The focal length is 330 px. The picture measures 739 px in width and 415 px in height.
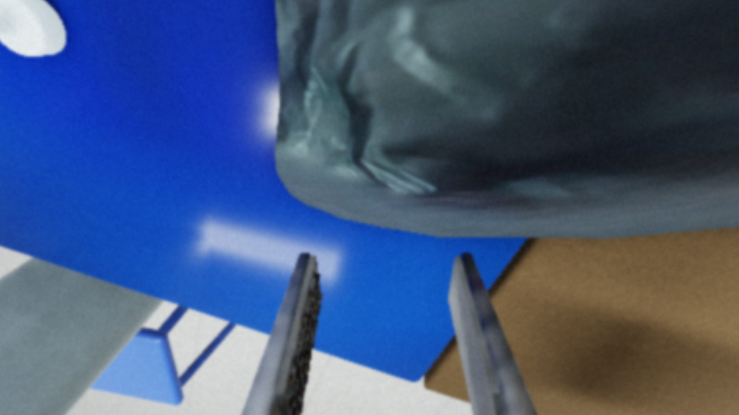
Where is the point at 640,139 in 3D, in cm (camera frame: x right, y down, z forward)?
(12.0, -3.1, 14.0)

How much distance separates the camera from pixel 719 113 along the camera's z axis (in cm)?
12.6

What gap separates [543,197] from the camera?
174mm

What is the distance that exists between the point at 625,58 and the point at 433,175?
0.09m

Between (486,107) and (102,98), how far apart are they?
0.778 feet

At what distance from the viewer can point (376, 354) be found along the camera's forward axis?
1.044 feet

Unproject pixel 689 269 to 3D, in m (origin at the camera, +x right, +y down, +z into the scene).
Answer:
(0.220, 0.041, 0.223)

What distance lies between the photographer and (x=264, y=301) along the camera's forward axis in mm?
298

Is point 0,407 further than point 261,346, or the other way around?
point 261,346

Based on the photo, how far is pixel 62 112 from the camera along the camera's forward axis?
0.22 metres

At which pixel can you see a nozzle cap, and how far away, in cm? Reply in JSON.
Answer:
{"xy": [25, 19], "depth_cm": 17.7}

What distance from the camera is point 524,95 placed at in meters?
0.14

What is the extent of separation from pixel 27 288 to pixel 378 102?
50.8 centimetres

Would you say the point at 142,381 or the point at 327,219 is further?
the point at 142,381

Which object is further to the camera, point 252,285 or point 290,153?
point 252,285

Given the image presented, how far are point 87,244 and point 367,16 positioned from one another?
301 millimetres

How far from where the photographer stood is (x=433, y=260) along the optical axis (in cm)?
24.9

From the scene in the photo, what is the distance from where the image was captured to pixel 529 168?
157 millimetres
